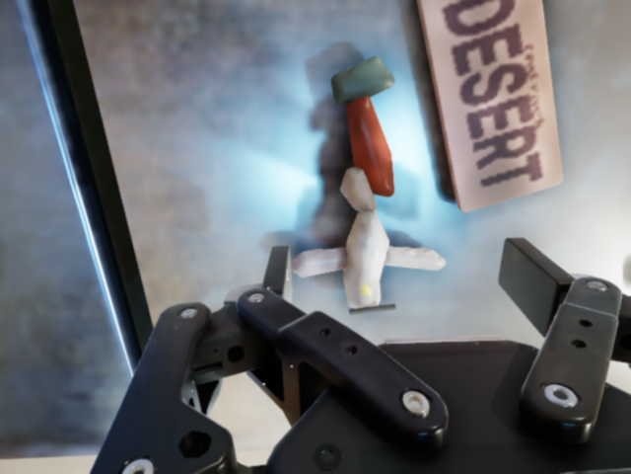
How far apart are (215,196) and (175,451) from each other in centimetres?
11.6

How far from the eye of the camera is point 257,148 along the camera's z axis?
0.161 meters

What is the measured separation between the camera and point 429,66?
0.150 m

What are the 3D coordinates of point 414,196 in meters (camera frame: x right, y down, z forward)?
(0.043, -0.018, 0.170)

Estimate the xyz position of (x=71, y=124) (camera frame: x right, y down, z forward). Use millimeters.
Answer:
(-101, -47, 162)

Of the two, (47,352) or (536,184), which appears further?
(47,352)

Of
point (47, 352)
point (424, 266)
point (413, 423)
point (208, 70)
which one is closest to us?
point (413, 423)

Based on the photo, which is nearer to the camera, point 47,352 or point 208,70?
point 208,70

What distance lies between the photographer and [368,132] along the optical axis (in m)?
0.148

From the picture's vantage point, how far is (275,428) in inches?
8.81

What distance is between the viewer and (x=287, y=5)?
0.463ft

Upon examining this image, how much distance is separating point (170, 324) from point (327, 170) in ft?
0.300

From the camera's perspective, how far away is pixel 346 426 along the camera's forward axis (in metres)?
0.074

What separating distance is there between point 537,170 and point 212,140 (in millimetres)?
134

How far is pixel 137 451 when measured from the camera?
0.068 meters

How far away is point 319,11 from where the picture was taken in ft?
0.466

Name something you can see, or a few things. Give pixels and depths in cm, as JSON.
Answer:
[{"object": "desert magnet", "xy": [501, 137], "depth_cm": 15.5}]

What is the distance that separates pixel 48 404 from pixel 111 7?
202 mm
